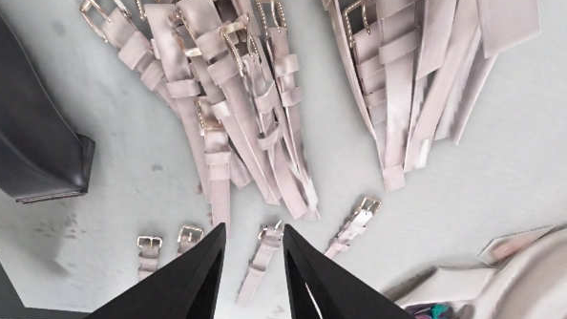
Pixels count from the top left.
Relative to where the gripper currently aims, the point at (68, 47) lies 13.5 centimetres left and 10.5 centimetres up.
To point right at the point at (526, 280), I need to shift 35.4 centimetres right and 14.5 centimetres down.
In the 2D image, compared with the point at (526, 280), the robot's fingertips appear higher.
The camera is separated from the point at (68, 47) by 13.4 centimetres.
